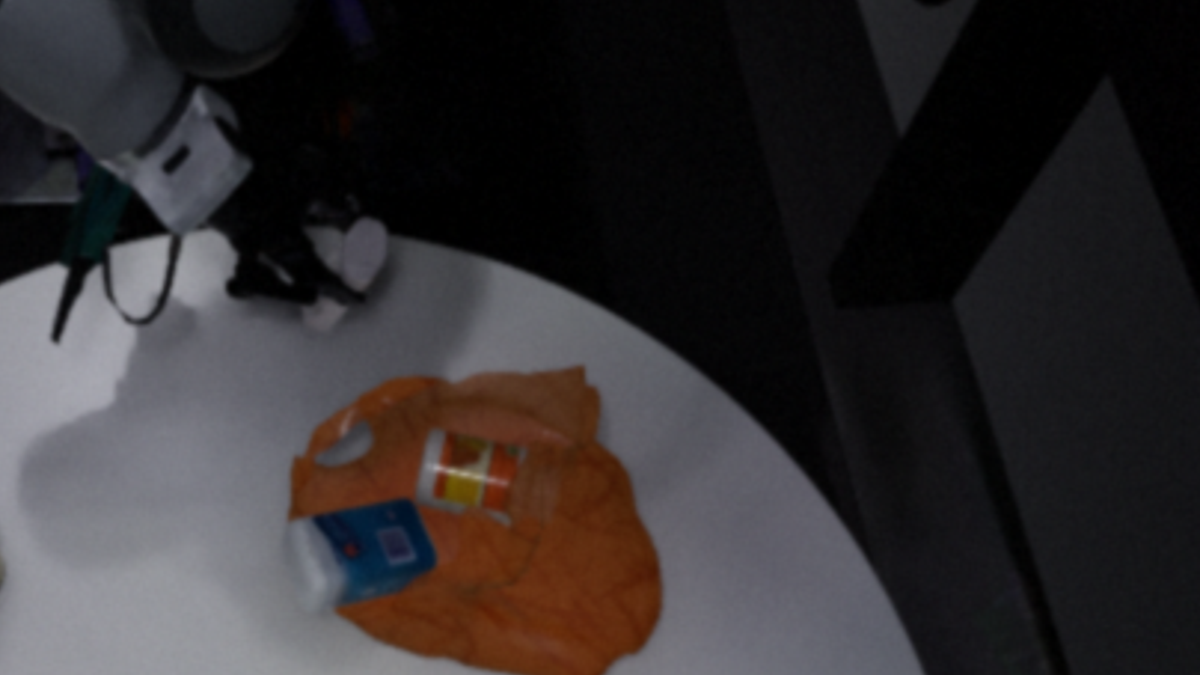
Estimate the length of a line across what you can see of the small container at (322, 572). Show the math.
True size ≈ 10.0 cm
Opposite edges: (285, 570), (430, 536)
Size in pixels = √((430 − 285)² + (570 − 536)²) = 149 px
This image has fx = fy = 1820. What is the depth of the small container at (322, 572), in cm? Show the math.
Distance = focal length × true size / size in pixels = 1820 × 10.0 / 149 = 122.1 cm
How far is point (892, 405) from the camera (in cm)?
251.2
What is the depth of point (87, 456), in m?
1.304
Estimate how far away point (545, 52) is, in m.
2.817
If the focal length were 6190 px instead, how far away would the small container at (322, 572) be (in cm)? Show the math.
Distance = focal length × true size / size in pixels = 6190 × 10.0 / 149 = 415.4 cm
